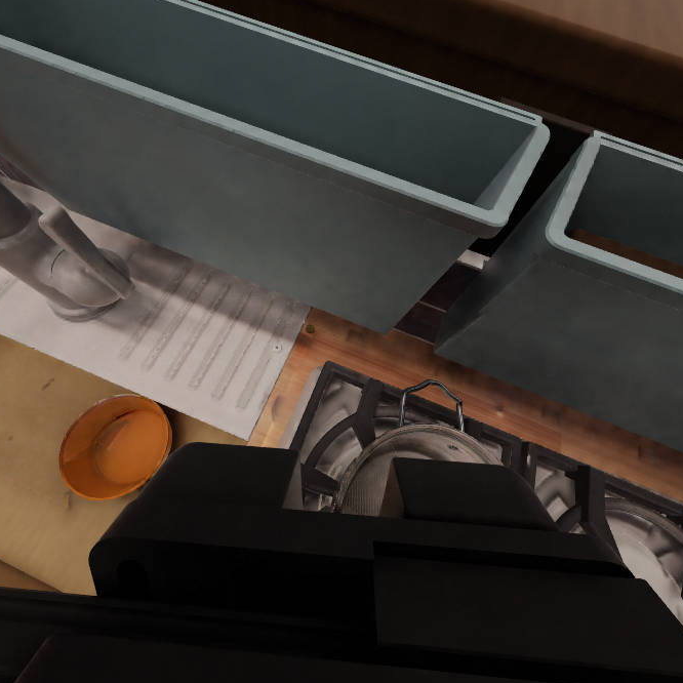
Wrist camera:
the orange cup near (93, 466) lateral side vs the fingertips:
left
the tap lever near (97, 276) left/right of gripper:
left
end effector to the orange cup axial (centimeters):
9
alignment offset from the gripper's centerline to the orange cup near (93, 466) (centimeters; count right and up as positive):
(-21, -7)
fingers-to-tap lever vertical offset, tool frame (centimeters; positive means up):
10
